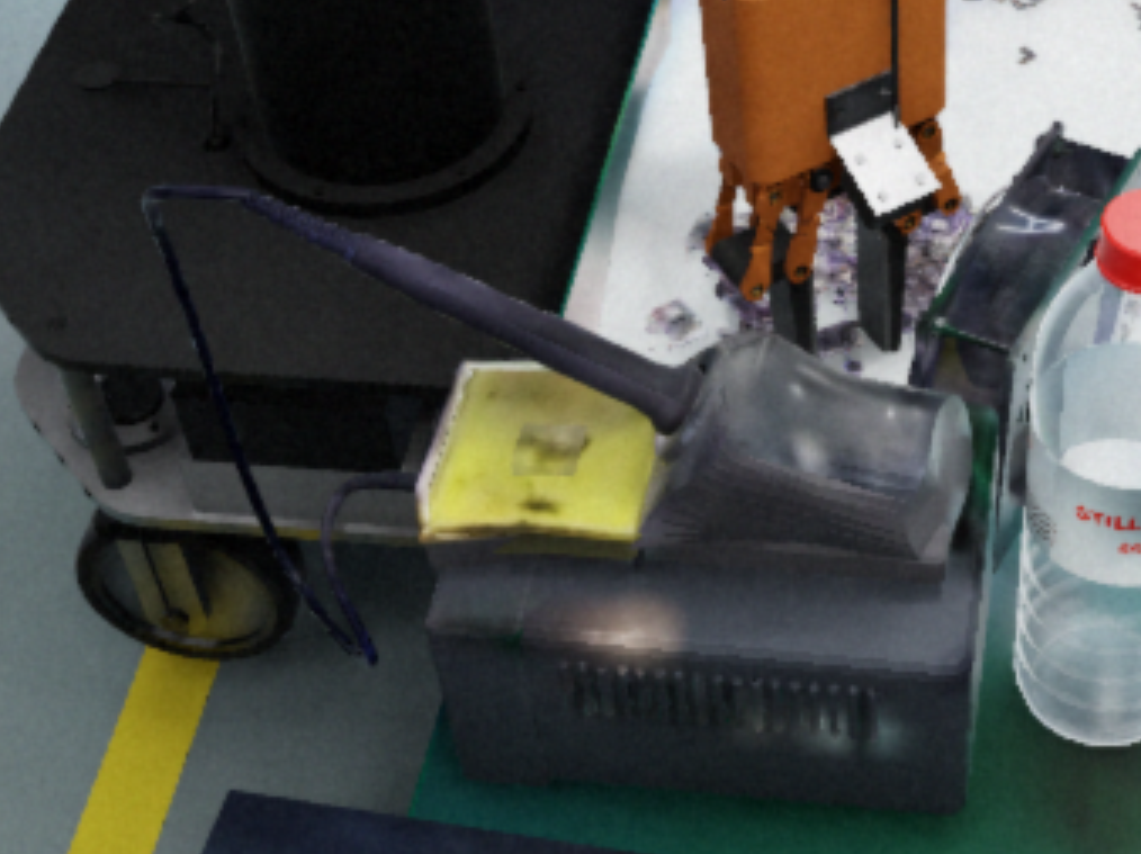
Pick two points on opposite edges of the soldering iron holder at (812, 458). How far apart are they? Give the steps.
Real span ≈ 6.7 cm
Endpoints: (789, 569), (831, 368)
Apparent span = √((831 − 789)² + (569 − 368)²) = 205 px
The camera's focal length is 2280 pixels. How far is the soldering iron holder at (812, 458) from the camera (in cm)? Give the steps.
Depth = focal length × real span / apparent span = 2280 × 6.7 / 205 = 74.5 cm
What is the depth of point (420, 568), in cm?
175.8
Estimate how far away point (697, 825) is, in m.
0.781
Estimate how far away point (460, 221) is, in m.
1.423
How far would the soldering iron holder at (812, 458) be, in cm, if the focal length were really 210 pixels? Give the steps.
Depth = focal length × real span / apparent span = 210 × 6.7 / 205 = 6.9 cm
